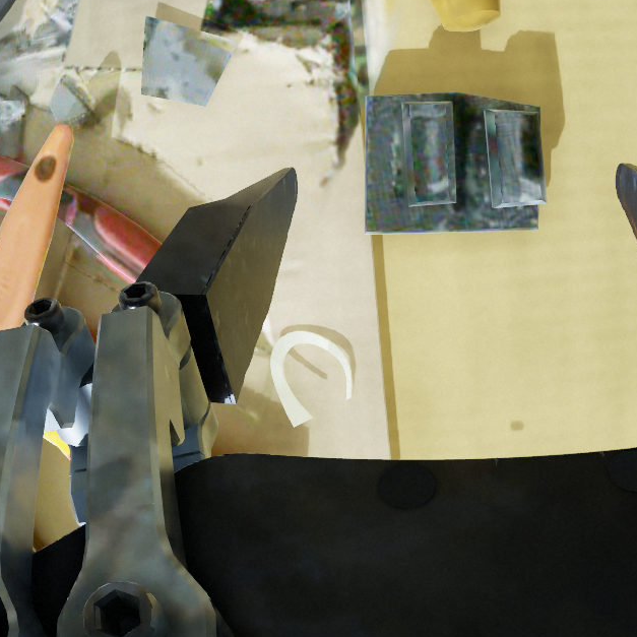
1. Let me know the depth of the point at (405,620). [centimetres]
3.7 centimetres
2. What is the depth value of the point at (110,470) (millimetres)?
42 millimetres
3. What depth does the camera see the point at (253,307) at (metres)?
0.097 metres
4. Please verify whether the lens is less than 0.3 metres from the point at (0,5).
Yes
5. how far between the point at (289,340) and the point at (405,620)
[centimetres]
15.1 centimetres
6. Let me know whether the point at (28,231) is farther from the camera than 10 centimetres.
Yes
